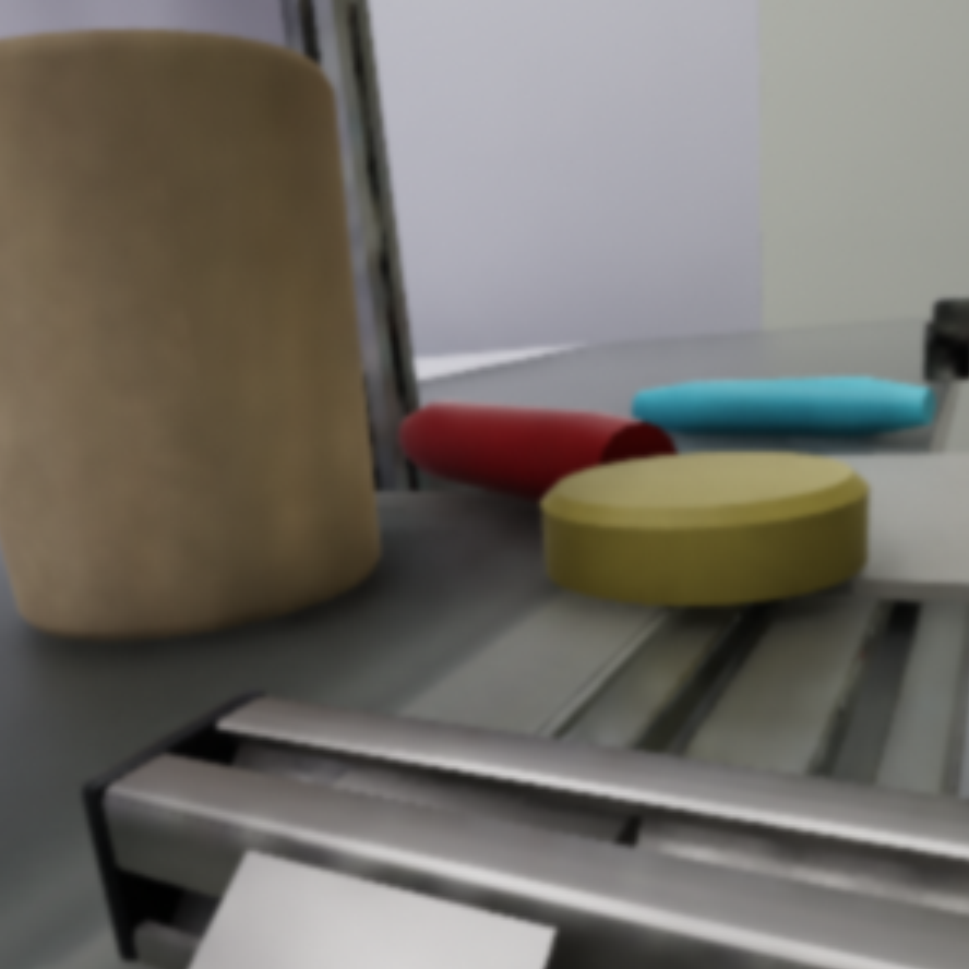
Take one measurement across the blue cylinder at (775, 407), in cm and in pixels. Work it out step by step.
Actual span: about 15.0 cm
Endpoints: (631, 407), (936, 407)
Apparent span = 936 - 631 = 305 px
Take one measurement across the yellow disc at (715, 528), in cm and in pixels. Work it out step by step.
Actual span: about 7.7 cm
Endpoints: (544, 528), (866, 528)
Apparent span = 866 - 544 = 322 px
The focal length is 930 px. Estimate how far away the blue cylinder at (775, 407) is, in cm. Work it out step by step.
Distance from the camera = focal length * actual span / apparent span = 930 * 15.0 / 305 = 45.7 cm
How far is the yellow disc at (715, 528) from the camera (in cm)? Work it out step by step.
Distance from the camera = focal length * actual span / apparent span = 930 * 7.7 / 322 = 22.2 cm
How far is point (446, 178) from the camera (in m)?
1.759
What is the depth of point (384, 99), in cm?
177.4
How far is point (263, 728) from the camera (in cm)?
12.0
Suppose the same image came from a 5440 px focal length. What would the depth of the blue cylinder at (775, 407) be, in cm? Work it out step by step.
Distance from the camera = focal length * actual span / apparent span = 5440 * 15.0 / 305 = 267.5 cm
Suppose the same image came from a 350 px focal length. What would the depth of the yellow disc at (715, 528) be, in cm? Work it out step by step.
Distance from the camera = focal length * actual span / apparent span = 350 * 7.7 / 322 = 8.4 cm
